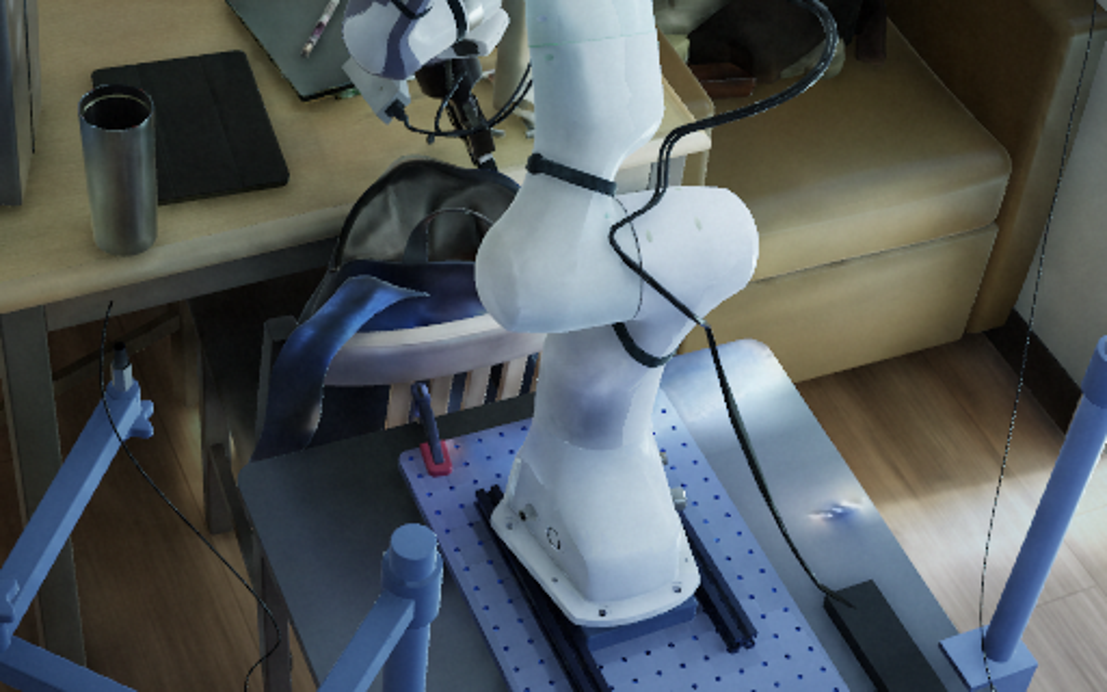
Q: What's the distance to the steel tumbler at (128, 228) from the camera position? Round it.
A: 7 feet
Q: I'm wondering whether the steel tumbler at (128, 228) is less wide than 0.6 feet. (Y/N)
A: Y
